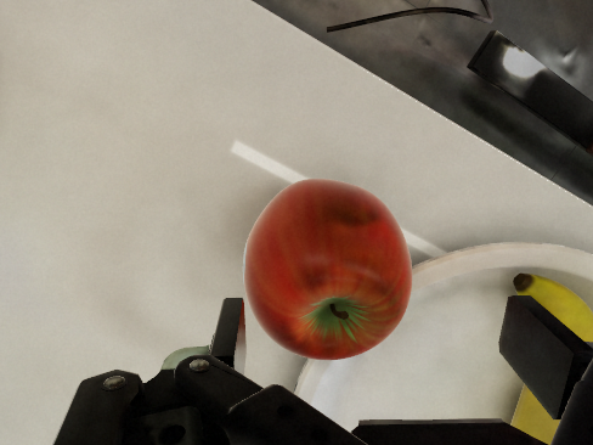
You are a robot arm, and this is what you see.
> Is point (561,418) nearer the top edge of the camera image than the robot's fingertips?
No.
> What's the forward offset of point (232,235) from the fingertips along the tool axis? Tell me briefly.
Approximately 8.1 centimetres.
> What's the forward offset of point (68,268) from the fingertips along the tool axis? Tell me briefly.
Approximately 7.9 centimetres.
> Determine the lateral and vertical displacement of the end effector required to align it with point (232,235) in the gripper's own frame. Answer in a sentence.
Go 5.4 centimetres to the left and 0.1 centimetres up.
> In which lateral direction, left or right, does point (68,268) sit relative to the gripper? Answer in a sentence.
For point (68,268), it's left.
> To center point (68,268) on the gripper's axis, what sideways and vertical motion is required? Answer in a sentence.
The alignment correction needed for point (68,268) in the tool frame is 13.9 centimetres to the left and 1.6 centimetres down.
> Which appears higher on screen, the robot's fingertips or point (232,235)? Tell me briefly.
Point (232,235) is higher in the photo.
